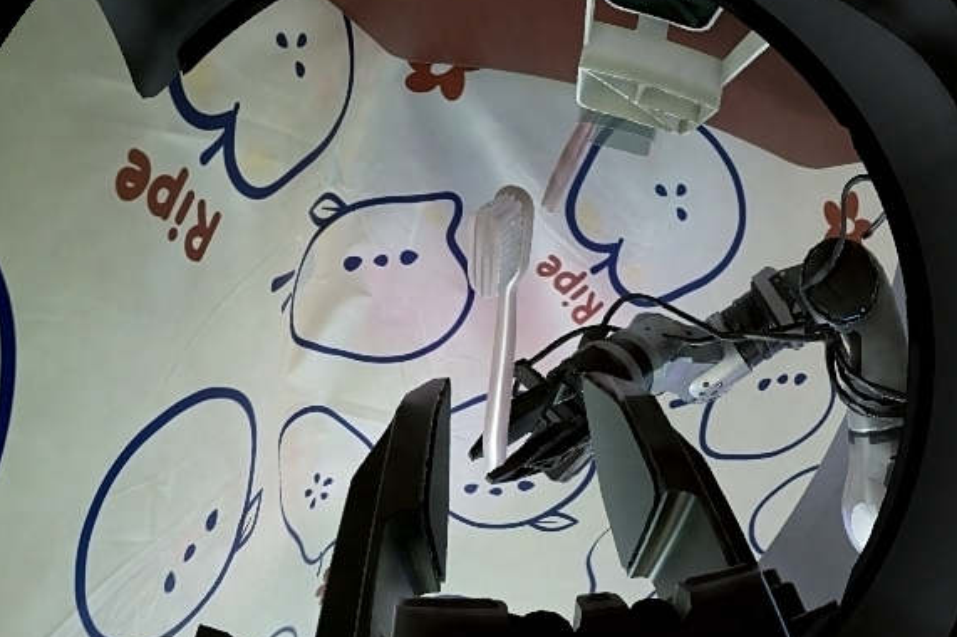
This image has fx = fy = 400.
How far is the fingertip position from the white toothbrush holder seen at 657,69 (cm)?
Distance is 19.0 centimetres.
Using the camera on the wrist, should the hand be nudged up or down to point right at the surface at 746,81?
Head up to aim at the surface at 746,81.
How far to the side of the end effector does the surface at 746,81 lie (cm)?
23.9 centimetres to the right or so.
As viewed from the wrist camera, by how much is the surface at 656,94 above or below the gripper's line (cm)?
10.0 centimetres up.
Tell me how far into the scene the surface at 746,81 sits, measured from the camera. Measure in cm.
Looks like 26.1 centimetres.
